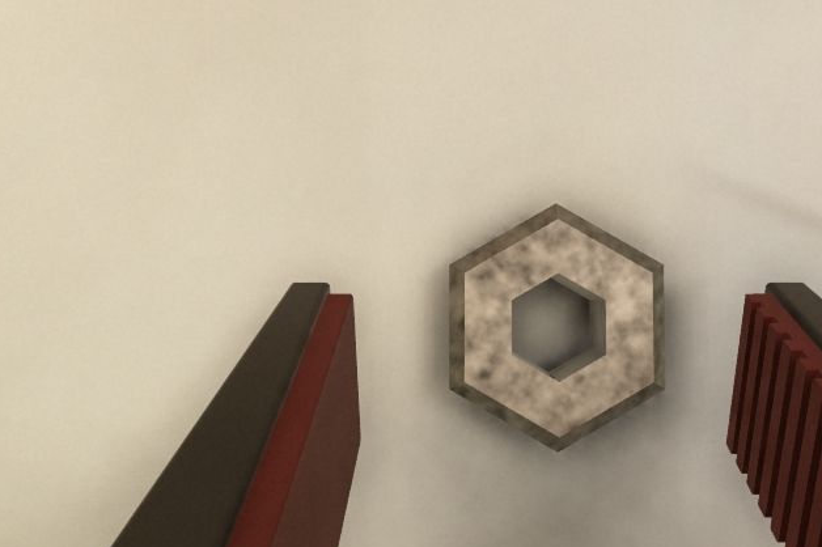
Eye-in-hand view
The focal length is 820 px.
Need depth of the metal hex nut from the camera. About 11.3 cm
How far should the jaws open to grab the metal hex nut? About 3.0 cm
